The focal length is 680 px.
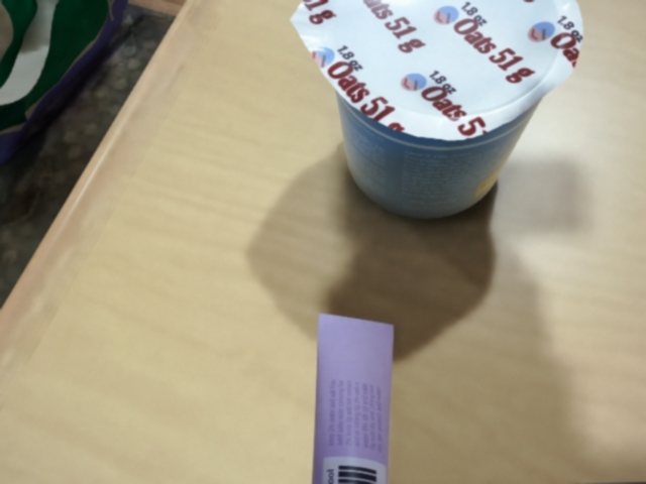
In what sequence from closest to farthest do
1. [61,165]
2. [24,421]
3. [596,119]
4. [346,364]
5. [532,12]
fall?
[346,364]
[532,12]
[24,421]
[596,119]
[61,165]

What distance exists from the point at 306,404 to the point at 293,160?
0.374 ft

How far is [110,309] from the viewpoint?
29.2 centimetres

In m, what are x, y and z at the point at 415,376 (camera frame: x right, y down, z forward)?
(0.037, 0.054, 0.274)

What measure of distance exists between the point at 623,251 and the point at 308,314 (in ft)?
0.452

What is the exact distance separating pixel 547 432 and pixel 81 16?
61.5 cm

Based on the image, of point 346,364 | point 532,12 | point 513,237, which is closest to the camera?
point 346,364

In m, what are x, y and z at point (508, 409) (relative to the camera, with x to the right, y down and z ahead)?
(0.072, 0.066, 0.267)

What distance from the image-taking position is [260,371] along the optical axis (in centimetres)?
27.8

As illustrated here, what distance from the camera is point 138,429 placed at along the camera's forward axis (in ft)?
0.885

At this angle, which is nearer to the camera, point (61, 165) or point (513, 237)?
point (513, 237)

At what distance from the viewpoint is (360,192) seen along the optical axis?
311 millimetres

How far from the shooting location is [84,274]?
29.9cm

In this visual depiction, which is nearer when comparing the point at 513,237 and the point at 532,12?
the point at 532,12

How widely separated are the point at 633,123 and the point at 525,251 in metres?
0.087

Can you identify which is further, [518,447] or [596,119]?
[596,119]

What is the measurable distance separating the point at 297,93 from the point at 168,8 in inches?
22.21

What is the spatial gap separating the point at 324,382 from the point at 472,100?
11.2 centimetres

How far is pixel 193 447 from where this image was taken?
266mm

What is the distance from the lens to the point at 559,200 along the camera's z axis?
305 mm

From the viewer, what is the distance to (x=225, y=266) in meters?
0.298

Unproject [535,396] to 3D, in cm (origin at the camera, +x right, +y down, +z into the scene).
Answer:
(8.4, 6.1, 26.9)

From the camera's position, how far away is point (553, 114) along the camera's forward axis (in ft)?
1.065
